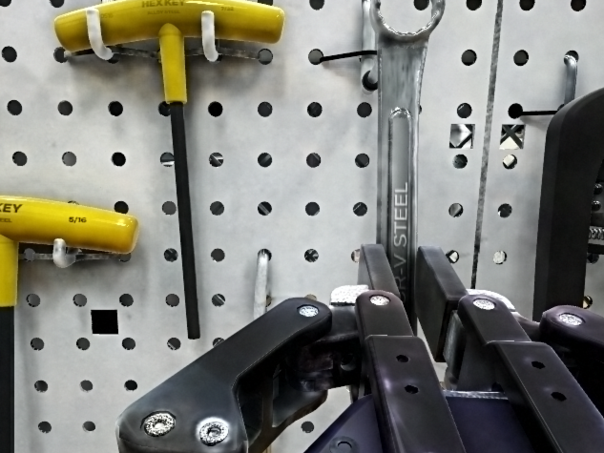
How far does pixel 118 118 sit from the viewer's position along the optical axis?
0.820 ft

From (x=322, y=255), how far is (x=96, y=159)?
129 millimetres

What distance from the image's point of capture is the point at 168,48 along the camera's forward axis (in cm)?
22.8

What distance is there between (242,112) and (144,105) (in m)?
0.050

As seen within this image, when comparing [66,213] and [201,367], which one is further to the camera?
[66,213]

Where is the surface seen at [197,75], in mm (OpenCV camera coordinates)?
(-54, -75, 250)

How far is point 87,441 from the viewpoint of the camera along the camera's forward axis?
26.9 cm

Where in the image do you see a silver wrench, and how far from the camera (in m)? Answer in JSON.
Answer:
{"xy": [406, 87], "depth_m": 0.180}

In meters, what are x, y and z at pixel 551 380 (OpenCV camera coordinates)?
(0.045, 0.029, 0.091)

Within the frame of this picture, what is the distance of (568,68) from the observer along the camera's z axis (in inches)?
10.16

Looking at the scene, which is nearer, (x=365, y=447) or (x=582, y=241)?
(x=365, y=447)

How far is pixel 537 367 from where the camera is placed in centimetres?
9.6

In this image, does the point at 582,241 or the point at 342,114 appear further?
the point at 342,114

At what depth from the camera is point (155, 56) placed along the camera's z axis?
24.5cm

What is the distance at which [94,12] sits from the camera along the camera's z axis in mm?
217

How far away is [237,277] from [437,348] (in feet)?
0.478

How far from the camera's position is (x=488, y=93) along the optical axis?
25.9 centimetres

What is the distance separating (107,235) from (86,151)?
0.050m
